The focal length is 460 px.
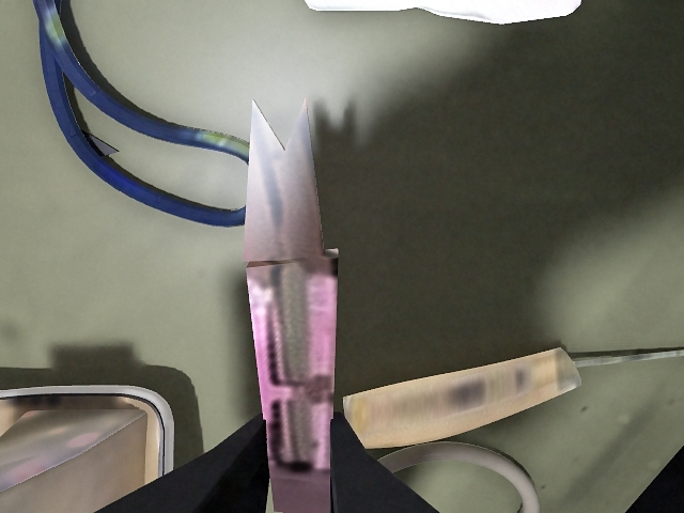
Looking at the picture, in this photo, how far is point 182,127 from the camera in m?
0.166

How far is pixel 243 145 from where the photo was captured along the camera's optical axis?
169 millimetres

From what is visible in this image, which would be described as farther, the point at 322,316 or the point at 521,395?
the point at 521,395

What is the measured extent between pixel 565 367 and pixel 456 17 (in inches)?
5.29

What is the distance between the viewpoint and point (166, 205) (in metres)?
0.172

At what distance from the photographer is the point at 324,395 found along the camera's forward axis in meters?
0.122

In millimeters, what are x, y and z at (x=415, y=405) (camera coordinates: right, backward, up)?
(28, -179, -58)

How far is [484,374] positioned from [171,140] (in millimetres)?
148

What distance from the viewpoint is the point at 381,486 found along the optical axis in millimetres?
81

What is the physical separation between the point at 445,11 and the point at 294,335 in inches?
4.53

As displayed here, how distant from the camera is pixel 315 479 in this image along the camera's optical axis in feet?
0.427

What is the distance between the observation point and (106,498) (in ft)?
0.509

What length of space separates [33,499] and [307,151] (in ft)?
0.410

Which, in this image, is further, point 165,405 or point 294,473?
point 165,405

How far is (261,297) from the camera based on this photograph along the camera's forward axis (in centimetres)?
11.3

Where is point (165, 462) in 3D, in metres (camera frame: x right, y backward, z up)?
(-0.067, -0.176, -0.078)

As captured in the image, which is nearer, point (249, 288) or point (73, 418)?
point (249, 288)

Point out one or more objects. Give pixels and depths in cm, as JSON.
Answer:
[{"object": "pink thread snips", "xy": [296, 432], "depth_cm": 12.5}, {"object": "blue shoelace", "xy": [58, 46], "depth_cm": 15.3}, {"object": "wooden tool handle", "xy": [395, 403], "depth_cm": 18.1}, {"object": "large scissors", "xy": [528, 492], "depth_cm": 20.7}]
